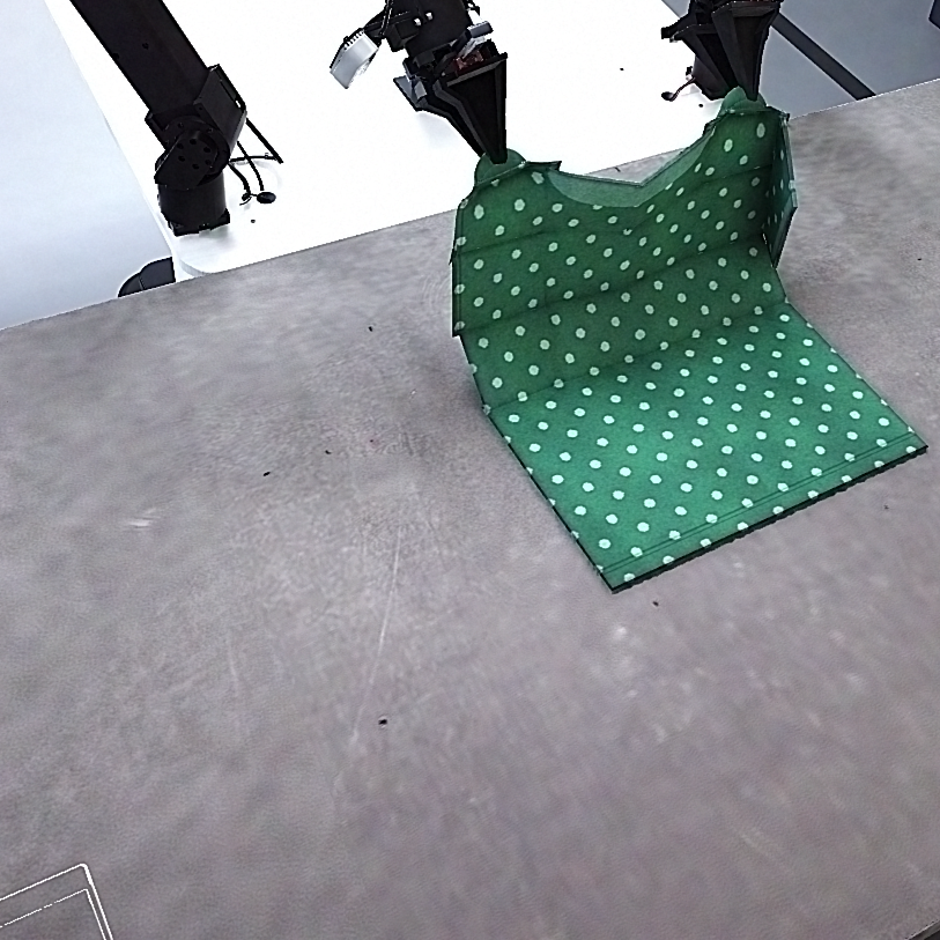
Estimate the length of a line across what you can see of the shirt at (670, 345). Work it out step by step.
Real size ≈ 31.1 cm
Edges: (600, 177), (747, 529)
Apparent size = √((747 − 600)² + (529 − 177)²) = 381 px
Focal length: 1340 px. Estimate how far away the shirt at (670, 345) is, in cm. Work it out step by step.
Depth = focal length × real size ÷ apparent size = 1340 × 31.1 ÷ 381 = 109.4 cm
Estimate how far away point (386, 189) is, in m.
1.329
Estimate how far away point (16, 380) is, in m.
1.108
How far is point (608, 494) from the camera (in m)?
1.078
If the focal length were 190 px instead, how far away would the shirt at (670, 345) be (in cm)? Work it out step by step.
Depth = focal length × real size ÷ apparent size = 190 × 31.1 ÷ 381 = 15.5 cm
